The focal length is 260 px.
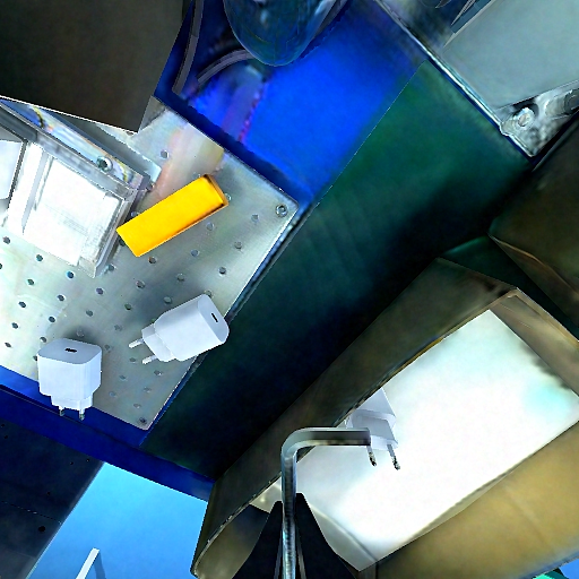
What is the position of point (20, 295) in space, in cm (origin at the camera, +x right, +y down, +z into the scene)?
(-22.7, 0.5, 22.4)

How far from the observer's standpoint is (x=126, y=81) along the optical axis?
14.6 centimetres

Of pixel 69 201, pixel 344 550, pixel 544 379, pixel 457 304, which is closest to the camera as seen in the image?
pixel 457 304

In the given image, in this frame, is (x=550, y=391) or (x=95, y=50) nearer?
(x=95, y=50)

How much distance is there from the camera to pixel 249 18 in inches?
5.69

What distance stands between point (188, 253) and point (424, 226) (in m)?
0.190

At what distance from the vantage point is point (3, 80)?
9.2cm

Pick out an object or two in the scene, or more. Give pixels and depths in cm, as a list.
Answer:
- orange block (204, 205): 18.3 cm
- white charger plug (181, 336): 20.5 cm
- dark green strip (357, 265): 22.3 cm
- cardboard box (411, 313): 20.1 cm
- cable (182, 77): 17.1 cm
- boxy fixture (59, 178): 18.3 cm

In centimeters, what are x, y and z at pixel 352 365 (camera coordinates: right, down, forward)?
(5.4, 6.5, 22.5)

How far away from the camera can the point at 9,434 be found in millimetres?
410

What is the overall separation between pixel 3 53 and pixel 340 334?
0.807ft

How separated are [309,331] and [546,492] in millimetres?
271

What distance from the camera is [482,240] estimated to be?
0.706 ft

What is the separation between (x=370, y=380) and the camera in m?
0.191

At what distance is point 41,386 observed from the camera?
0.734ft

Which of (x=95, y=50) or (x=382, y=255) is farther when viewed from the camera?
(x=382, y=255)

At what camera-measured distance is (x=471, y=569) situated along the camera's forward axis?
0.267 metres

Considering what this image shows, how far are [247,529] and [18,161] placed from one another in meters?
0.411
